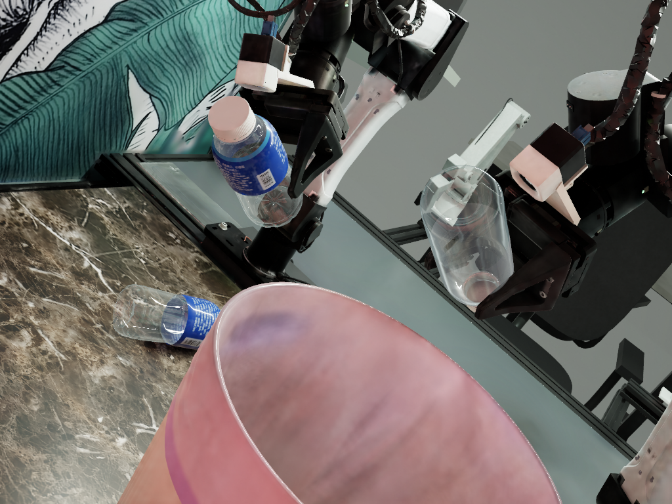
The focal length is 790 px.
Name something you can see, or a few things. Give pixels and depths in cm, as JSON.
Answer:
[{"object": "clear plastic bottle", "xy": [239, 164], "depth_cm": 68.7}]

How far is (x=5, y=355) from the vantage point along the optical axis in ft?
2.558

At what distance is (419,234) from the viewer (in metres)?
1.844

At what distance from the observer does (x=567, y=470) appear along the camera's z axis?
1261mm

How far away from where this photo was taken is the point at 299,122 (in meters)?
0.787

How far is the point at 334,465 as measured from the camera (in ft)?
2.098

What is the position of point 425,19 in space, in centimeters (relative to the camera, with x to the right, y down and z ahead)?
(11.0, -28.5, 96.7)

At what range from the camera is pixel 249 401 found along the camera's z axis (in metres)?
0.600

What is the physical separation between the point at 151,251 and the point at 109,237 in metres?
0.062

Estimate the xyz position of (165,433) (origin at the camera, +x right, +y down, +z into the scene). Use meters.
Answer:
(-0.100, 0.106, 0.464)

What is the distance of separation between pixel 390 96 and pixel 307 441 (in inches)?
22.55

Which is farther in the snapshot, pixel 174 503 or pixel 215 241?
pixel 215 241

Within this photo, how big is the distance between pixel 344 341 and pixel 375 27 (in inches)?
14.54

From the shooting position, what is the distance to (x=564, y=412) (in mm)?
1447

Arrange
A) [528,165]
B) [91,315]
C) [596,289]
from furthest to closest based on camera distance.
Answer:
[596,289] > [91,315] > [528,165]

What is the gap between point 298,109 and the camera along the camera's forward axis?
0.754m

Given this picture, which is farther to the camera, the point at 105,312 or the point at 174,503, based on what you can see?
the point at 105,312

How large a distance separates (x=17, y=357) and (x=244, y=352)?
13.48 inches
